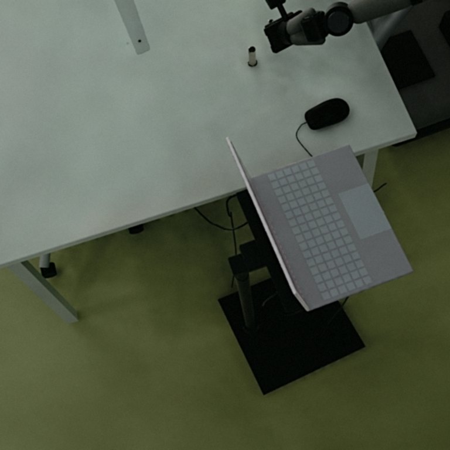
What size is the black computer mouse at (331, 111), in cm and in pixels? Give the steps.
Physical size ≈ 11.3 cm
Opposite edges: (305, 120), (349, 106)
Apparent size = √((349 - 305)² + (120 - 106)²) = 46 px
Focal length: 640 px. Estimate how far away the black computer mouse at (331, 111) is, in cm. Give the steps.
Distance = focal length × physical size / apparent size = 640 × 11.3 / 46 = 157.2 cm
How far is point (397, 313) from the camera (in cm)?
216.8
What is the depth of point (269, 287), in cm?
222.4
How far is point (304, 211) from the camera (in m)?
1.35
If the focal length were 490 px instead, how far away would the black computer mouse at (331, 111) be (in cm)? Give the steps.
Distance = focal length × physical size / apparent size = 490 × 11.3 / 46 = 120.4 cm
